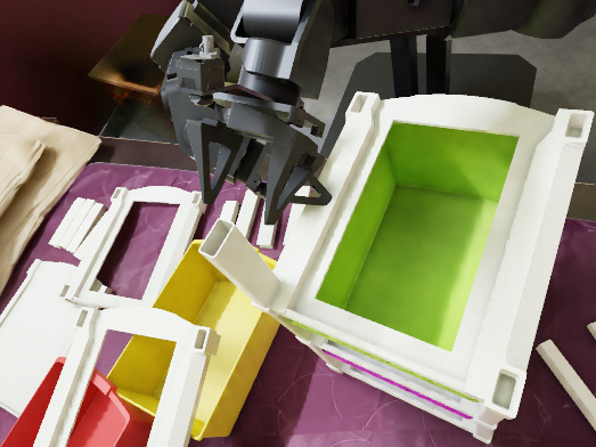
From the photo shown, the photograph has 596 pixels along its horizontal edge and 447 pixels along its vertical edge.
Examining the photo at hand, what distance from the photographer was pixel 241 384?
78.0 cm

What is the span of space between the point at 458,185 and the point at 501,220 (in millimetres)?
226

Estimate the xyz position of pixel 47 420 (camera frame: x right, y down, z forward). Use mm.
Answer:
(-442, 347, 717)

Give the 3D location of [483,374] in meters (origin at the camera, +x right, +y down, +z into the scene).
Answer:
(0.175, 0.142, 0.398)

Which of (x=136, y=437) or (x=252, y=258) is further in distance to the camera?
(x=136, y=437)

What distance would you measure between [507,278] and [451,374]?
4.39 inches

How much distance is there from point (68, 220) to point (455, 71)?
1346mm

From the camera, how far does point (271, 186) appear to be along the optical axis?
34.6cm

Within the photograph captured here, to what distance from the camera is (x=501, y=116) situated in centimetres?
52.4

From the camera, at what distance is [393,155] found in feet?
2.245

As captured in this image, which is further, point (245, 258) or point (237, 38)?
point (245, 258)

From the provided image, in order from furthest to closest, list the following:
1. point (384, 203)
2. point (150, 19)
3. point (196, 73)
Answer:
point (150, 19) > point (384, 203) > point (196, 73)

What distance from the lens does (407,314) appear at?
630 millimetres

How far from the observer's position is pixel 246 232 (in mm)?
1023

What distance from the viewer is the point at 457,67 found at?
1.439 metres

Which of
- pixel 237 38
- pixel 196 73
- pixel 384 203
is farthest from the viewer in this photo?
pixel 384 203

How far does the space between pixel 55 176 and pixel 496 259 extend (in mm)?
1278

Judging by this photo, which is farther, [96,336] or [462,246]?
[96,336]

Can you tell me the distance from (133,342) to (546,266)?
713mm

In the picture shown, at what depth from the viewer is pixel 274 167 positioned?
1.111 ft

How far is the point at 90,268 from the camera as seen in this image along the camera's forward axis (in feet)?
3.438

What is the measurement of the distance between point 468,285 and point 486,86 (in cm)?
99.1

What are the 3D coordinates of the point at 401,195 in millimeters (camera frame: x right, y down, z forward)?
(181, -49, 728)
